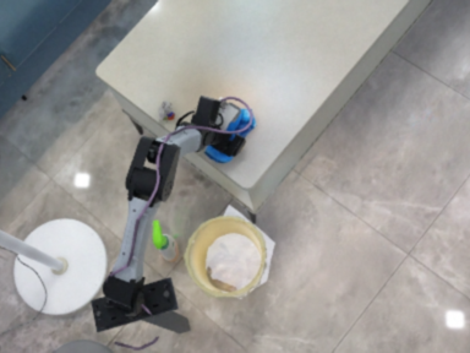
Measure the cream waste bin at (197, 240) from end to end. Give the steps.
True span ≈ 25.7 cm
Edges: (183, 257), (266, 257)
Apparent span = 266 - 183 = 83 px
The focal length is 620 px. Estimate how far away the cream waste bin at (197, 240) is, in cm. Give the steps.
Distance from the camera = focal length × true span / apparent span = 620 × 25.7 / 83 = 192.0 cm
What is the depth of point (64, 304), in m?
2.22
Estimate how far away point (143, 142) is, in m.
1.38
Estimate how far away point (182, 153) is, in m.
1.48
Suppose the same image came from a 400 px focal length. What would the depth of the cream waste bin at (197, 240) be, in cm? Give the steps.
Distance from the camera = focal length × true span / apparent span = 400 × 25.7 / 83 = 123.9 cm
